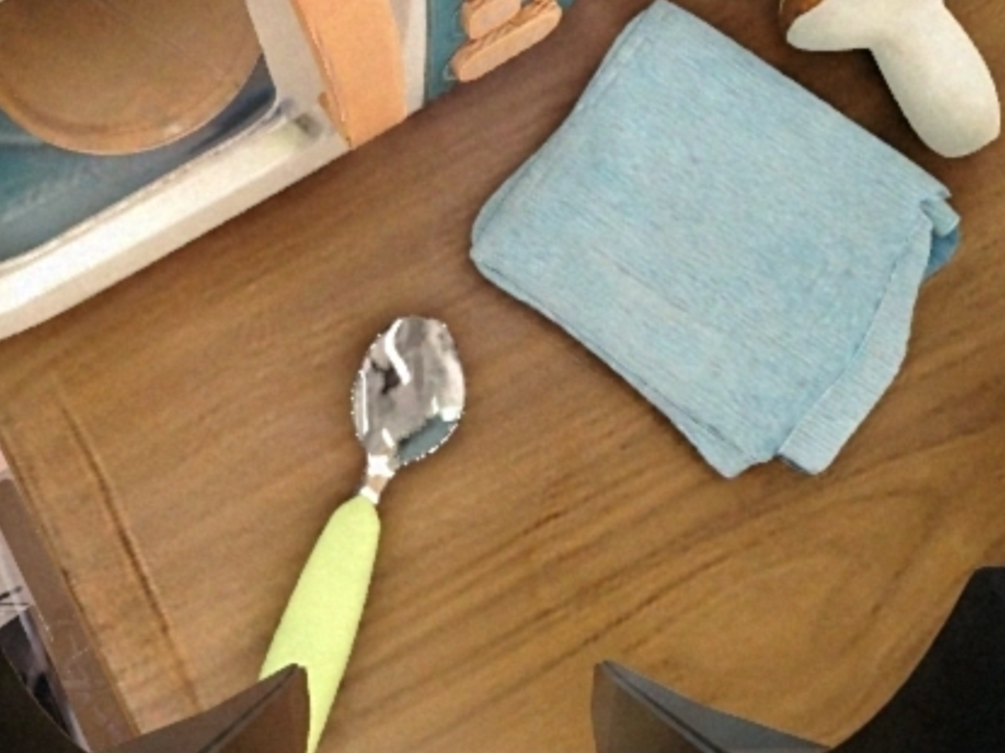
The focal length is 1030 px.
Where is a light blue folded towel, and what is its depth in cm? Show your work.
Location: (766, 187)
Edge pixels: (567, 118), (893, 377)
Size in the image = sqrt((893 - 567)^2 + (377 - 118)^2) = 416 px
Physical size ≈ 12.4 cm
Depth = focal length * physical size / size in the image = 1030 * 12.4 / 416 = 30.7 cm
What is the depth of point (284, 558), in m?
0.299
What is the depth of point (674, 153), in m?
0.318
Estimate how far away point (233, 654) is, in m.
0.293
